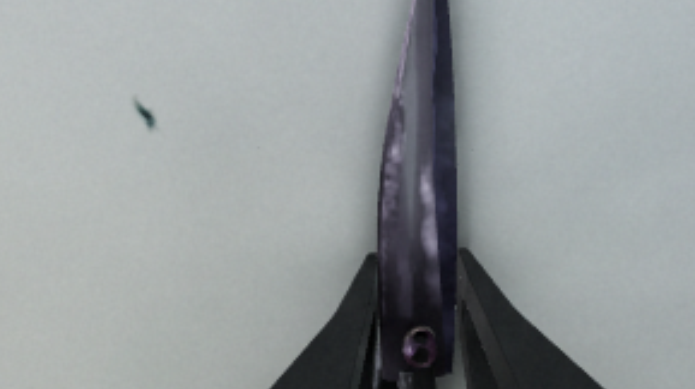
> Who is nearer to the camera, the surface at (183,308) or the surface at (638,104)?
The surface at (638,104).
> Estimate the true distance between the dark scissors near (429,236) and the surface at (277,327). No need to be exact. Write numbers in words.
Six centimetres.
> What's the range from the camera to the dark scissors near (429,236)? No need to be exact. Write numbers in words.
Twelve centimetres.
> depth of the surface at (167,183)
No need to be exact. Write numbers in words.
Fourteen centimetres.
